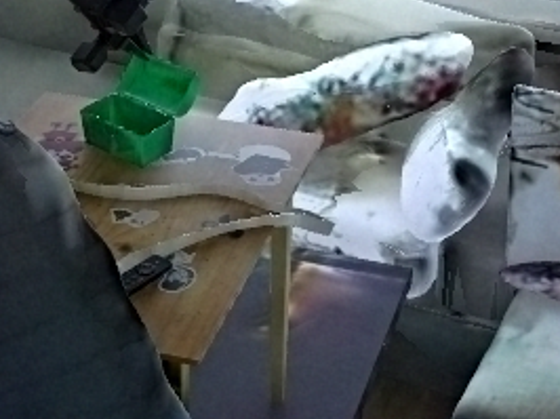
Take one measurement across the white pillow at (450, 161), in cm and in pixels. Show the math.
Actual size ≈ 41.4 cm
Opposite edges: (421, 239), (488, 61)
Size in the image = √((488 - 421)² + (239 - 61)²) = 190 px
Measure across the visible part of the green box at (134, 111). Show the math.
Actual size ≈ 17.8 cm
Opposite edges: (114, 155), (159, 59)
Size in the image = √((159 - 114)² + (155 - 59)²) = 106 px
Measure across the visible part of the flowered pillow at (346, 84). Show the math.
Actual size ≈ 19.5 cm
Opposite edges: (338, 57), (363, 134)
Size in the image = √((363 - 338)² + (134 - 57)²) = 81 px
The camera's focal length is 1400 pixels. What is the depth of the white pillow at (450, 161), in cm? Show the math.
Depth = focal length · actual size / size in the image = 1400 · 41.4 / 190 = 305.1 cm
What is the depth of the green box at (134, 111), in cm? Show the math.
Depth = focal length · actual size / size in the image = 1400 · 17.8 / 106 = 235.1 cm
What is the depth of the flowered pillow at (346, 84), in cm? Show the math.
Depth = focal length · actual size / size in the image = 1400 · 19.5 / 81 = 337.0 cm
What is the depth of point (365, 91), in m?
3.18
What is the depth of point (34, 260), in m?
1.40
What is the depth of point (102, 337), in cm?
147.5
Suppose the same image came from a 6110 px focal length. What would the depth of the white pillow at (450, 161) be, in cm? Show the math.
Depth = focal length · actual size / size in the image = 6110 · 41.4 / 190 = 1331.3 cm
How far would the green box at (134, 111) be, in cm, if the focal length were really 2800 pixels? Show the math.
Depth = focal length · actual size / size in the image = 2800 · 17.8 / 106 = 470.2 cm
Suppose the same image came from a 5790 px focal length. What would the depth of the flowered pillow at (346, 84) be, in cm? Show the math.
Depth = focal length · actual size / size in the image = 5790 · 19.5 / 81 = 1393.9 cm
